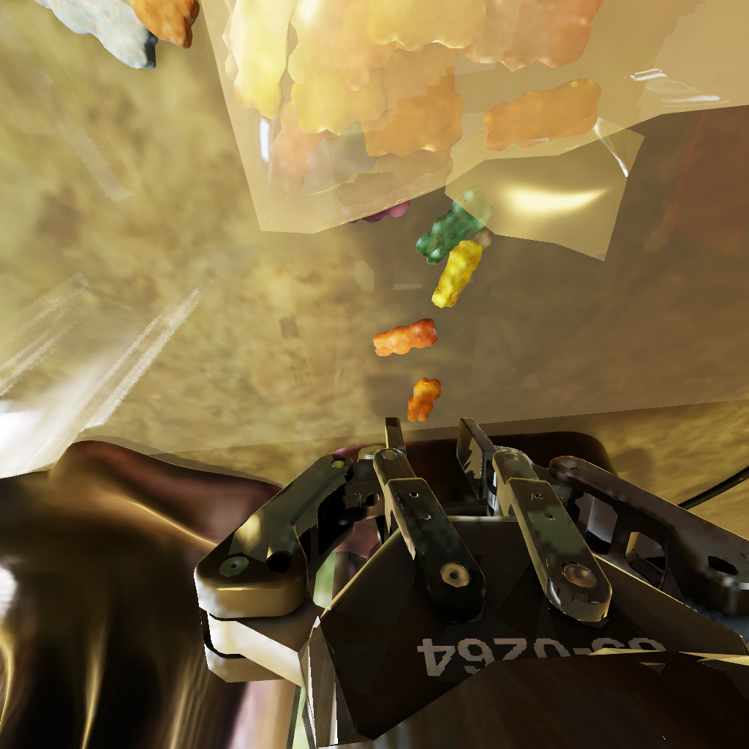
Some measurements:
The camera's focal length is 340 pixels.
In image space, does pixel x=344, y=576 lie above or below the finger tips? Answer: below
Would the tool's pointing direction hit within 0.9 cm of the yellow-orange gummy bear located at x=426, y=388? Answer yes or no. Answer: no
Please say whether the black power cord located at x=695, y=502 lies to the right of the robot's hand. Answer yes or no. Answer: yes
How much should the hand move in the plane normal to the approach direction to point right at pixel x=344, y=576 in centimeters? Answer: left: 4.5 cm, then down: 10.0 cm
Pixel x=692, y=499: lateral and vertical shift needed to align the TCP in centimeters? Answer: right: 22.3 cm, then down: 8.8 cm
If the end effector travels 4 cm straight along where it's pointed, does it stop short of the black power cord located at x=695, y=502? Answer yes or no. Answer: yes
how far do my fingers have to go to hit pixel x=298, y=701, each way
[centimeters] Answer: left: 9.6 cm, then down: 30.2 cm, then forward: 6.9 cm
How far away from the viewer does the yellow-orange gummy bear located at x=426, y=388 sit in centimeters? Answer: approximately 17.1 cm
